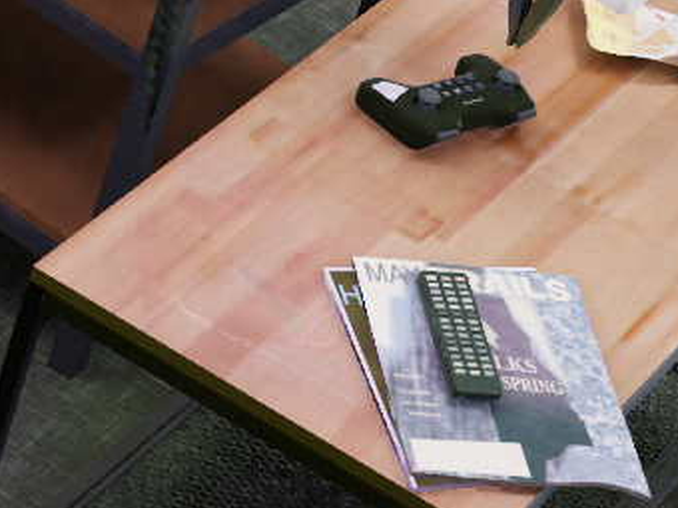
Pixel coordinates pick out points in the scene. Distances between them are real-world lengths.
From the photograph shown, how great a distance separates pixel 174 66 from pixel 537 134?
0.35 metres

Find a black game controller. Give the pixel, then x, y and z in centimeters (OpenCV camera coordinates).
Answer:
[457,108], at (10.8, -13.2, 340.7)

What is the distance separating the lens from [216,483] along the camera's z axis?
3531 mm

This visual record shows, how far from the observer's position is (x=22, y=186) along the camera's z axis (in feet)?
12.31

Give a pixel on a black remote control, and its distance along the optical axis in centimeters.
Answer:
[453,289], 320.2 centimeters

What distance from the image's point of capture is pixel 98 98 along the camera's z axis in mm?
3907

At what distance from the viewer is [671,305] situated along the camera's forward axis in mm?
3326

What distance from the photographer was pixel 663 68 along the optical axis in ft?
11.94

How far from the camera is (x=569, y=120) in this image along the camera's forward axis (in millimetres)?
3518

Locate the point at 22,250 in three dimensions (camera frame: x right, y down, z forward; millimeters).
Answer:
(-328, -4, 3908)

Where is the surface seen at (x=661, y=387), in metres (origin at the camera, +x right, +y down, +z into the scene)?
(0.330, 0.137, 3.849)

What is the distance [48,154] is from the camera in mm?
3805

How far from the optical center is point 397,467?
3037mm

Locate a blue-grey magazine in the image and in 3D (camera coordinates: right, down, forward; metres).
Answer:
(549, 417), at (0.175, 0.136, 3.129)
